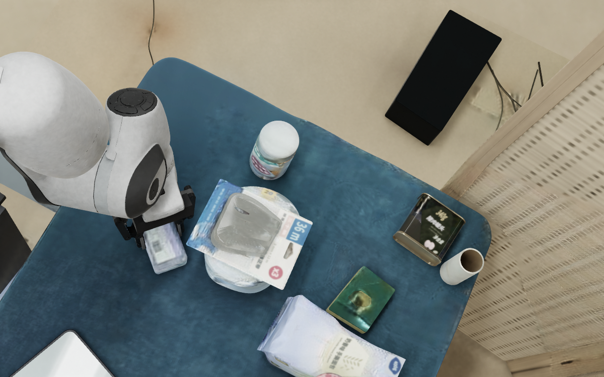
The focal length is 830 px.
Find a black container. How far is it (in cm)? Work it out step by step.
Position in the image: (424, 220)
Opposite edges: (413, 253), (445, 205)
Apparent size = √((445 − 413)² + (253 − 205)²) = 58 px
True size ≈ 10.4 cm
Distance from the camera = focal length × true size ÷ apparent size = 830 × 10.4 ÷ 58 = 148.8 cm
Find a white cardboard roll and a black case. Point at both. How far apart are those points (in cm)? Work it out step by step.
White cardboard roll: pixel (463, 259), depth ≈ 148.4 cm
Black case: pixel (461, 62), depth ≈ 236.8 cm
Gap across the image ≈ 51.2 cm
Depth gap = 236.8 − 148.4 = 88.4 cm
Straight-line distance = √(gap across the image² + depth gap²) = √(51.2² + 88.4²) = 102.2 cm
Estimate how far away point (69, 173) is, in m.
0.92
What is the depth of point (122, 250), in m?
1.42
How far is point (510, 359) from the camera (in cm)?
216.0
